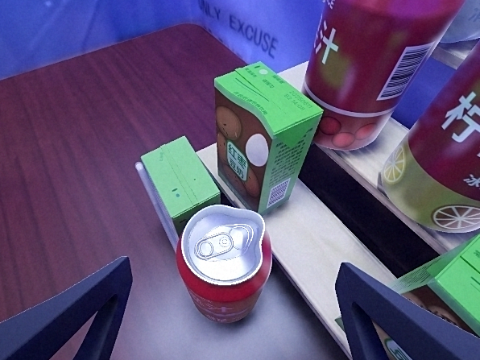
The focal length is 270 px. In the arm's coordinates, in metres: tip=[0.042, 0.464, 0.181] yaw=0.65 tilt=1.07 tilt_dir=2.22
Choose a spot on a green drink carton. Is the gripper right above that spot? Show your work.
Green drink carton: at (251, 126)
Where the gripper would land: (228, 324)
Gap right in the picture ≈ 0.011 m
Gap up in the picture ≈ 0.097 m
Picture right, in the arm's axes = (cos(yaw), sin(yaw)) = (cos(0.65), sin(0.65)) = (0.796, 0.605)
Picture up, in the arm's axes = (-sin(yaw), cos(yaw)) = (-0.605, 0.796)
Move = gap right × picture right + gap up × picture up = 0.011 × (0.796, 0.605) + 0.097 × (-0.605, 0.796) = (-0.050, 0.084) m
Goal = tip + move = (0.042, 0.464) + (-0.050, 0.084) = (-0.008, 0.548) m
Length of the move = √((-0.050)² + 0.084²) = 0.098 m
Lined up (within 0.02 m)? 0.098 ≥ 0.02, so no
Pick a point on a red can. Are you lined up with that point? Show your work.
Red can: at (211, 260)
Where the gripper would land: (228, 324)
Gap right in the picture ≈ -0.012 m
Gap up in the picture ≈ 0.020 m
Picture right, in the arm's axes = (cos(yaw), sin(yaw)) = (cos(0.65), sin(0.65)) = (0.796, 0.605)
Picture up, in the arm's axes = (-sin(yaw), cos(yaw)) = (-0.605, 0.796)
Move = gap right × picture right + gap up × picture up = -0.012 × (0.796, 0.605) + 0.020 × (-0.605, 0.796) = (-0.022, 0.009) m
Goal = tip + move = (0.042, 0.464) + (-0.022, 0.009) = (0.020, 0.473) m
Length of the move = √((-0.022)² + 0.009²) = 0.024 m
Lined up (within 0.02 m)? 0.024 ≥ 0.02, so no
